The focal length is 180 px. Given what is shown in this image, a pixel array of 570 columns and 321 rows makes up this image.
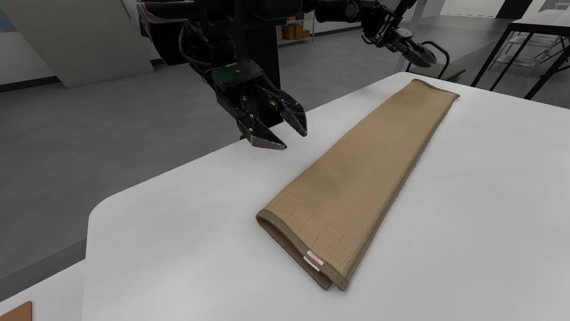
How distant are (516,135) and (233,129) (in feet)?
6.272

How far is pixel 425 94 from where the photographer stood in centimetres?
63.5

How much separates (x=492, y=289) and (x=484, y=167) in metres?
0.274

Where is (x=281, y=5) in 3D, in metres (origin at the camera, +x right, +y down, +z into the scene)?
(-0.008, -0.506, 0.585)

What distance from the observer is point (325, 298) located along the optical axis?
0.245m

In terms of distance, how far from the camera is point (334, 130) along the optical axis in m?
0.524

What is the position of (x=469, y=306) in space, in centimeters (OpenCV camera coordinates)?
(23.3, 18.2, 22.5)

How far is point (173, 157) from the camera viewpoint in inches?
66.01

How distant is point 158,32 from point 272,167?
322 mm

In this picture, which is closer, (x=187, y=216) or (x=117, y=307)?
(x=117, y=307)

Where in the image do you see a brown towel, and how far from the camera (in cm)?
(339, 213), 32.3 cm

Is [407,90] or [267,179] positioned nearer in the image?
[267,179]

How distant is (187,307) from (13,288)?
150.3 centimetres

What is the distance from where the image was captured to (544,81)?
41.29 inches

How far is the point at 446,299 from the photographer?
23.2 cm

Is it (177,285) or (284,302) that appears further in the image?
(177,285)

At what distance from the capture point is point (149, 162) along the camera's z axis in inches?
64.71

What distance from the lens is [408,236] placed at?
29.3 cm
